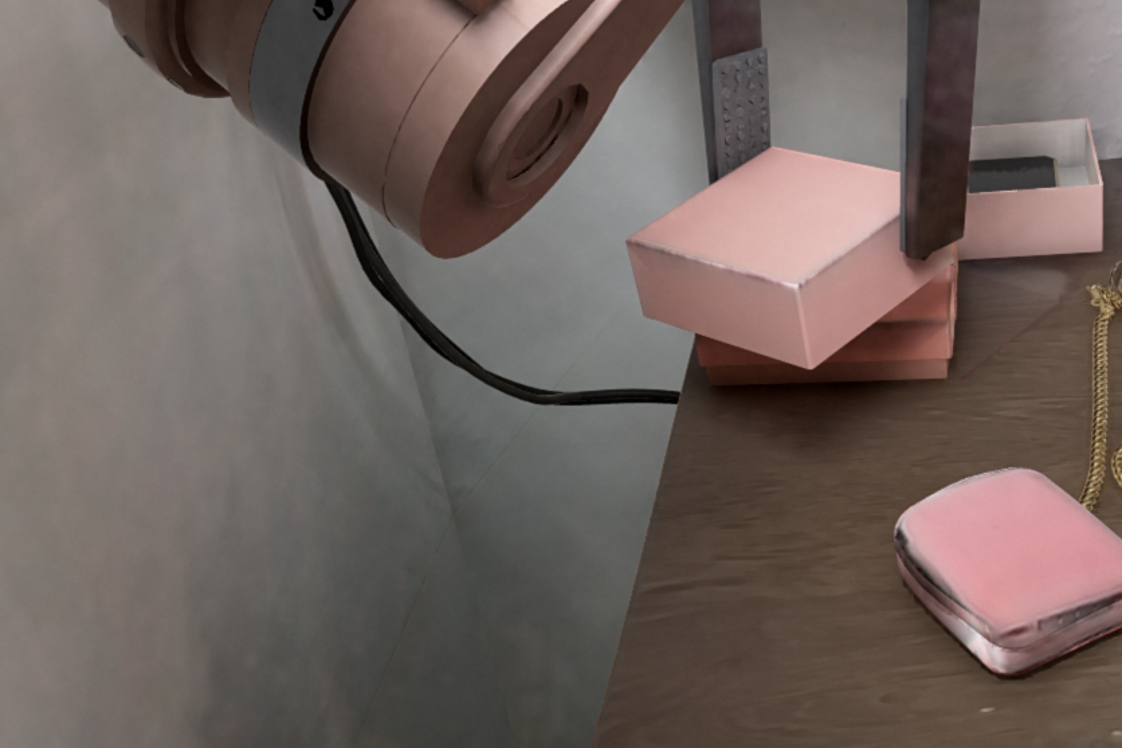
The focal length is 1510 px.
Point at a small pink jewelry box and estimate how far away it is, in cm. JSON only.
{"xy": [1058, 557], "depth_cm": 41.0}
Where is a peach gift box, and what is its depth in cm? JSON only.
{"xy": [906, 371], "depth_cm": 54.0}
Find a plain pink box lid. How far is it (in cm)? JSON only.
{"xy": [804, 246], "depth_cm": 45.7}
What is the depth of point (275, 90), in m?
0.28
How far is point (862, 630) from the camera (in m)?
0.43
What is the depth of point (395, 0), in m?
0.27
